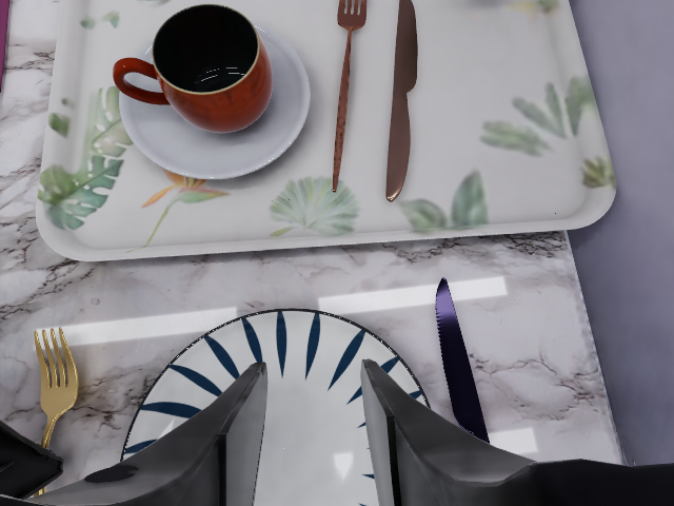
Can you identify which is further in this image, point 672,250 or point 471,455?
point 672,250

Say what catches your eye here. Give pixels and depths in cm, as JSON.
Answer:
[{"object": "dark purple knife", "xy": [458, 368], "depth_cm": 27.8}, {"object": "gold fork", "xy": [56, 403], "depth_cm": 25.8}, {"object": "orange-red cup", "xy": [219, 52], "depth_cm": 30.7}, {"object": "copper fork", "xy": [348, 24], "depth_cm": 34.4}, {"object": "brown knife", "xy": [410, 44], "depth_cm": 34.1}]

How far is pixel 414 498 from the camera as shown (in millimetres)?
75

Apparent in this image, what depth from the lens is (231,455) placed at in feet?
0.28

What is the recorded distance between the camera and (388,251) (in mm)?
302

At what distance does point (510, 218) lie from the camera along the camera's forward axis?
0.30 metres

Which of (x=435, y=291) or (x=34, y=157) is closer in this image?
(x=435, y=291)

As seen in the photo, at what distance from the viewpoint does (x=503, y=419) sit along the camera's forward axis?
0.895 ft

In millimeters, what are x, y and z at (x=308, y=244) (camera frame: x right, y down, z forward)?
(-22, -7, 281)

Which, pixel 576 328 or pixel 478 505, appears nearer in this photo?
pixel 478 505

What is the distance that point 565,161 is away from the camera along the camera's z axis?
0.32 meters

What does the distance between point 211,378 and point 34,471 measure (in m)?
0.11

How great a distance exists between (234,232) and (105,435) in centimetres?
17.1

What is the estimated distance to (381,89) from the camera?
332 millimetres

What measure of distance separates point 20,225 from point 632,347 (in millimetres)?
496

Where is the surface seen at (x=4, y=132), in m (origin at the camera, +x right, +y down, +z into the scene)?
(-0.286, -0.104, 0.322)

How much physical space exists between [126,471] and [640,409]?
0.37 meters

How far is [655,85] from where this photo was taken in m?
0.26
